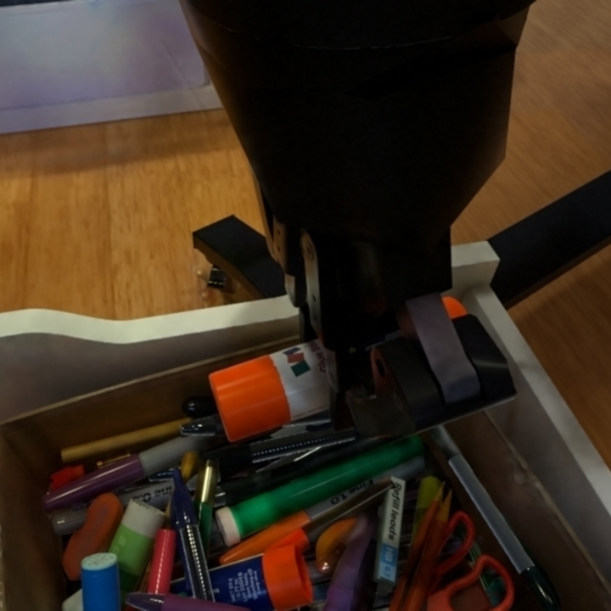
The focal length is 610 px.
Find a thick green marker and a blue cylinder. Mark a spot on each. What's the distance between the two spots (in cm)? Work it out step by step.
Thick green marker: pixel (348, 476), depth ≈ 33.0 cm
Blue cylinder: pixel (92, 579), depth ≈ 25.9 cm
Difference in the image plane ≈ 12.1 cm
Depth difference = 33.0 - 25.9 = 7.1 cm
Total distance = sqrt(difference in the image plane^2 + depth difference^2) = sqrt(12.1^2 + 7.1^2) = 14.0 cm
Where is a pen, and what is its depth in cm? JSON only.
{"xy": [513, 546], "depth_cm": 27.9}
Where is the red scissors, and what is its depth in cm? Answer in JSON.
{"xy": [442, 604], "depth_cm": 28.3}
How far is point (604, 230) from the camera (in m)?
0.830
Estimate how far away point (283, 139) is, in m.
0.120
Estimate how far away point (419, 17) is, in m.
0.095
